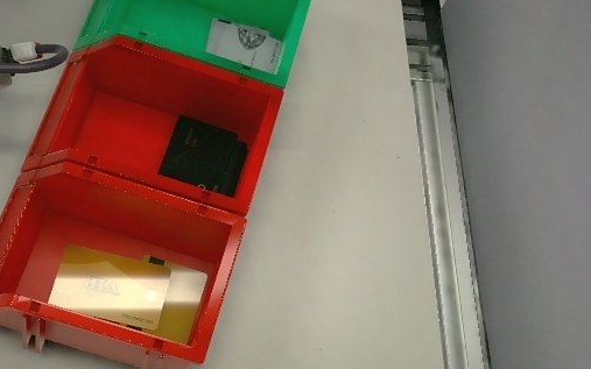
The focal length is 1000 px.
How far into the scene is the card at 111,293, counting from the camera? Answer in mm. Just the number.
786
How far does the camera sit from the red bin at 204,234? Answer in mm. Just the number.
776
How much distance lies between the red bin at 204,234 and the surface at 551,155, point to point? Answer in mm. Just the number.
287
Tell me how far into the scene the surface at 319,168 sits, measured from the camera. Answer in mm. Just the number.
885
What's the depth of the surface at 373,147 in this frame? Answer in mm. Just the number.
907
